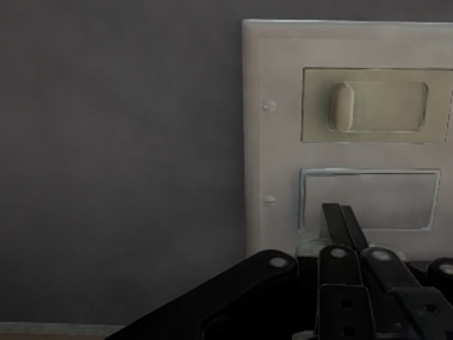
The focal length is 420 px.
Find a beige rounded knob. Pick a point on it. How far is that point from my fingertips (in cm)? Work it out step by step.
Where the fingertips would meet: at (333, 228), depth ≈ 17.1 cm
Beige rounded knob: at (345, 91), depth ≈ 17.9 cm
Forward = object depth - fingertip depth = 17.9 - 17.1 = 0.8 cm
Right of the fingertips ≈ 0.6 cm
Down from the fingertips ≈ -5.7 cm
Distance = √(forward² + right² + down²) = √(0.8² + 0.6² + (-5.7)²) = 5.8 cm
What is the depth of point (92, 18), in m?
0.178
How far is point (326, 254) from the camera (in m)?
0.123
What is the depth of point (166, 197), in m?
0.207
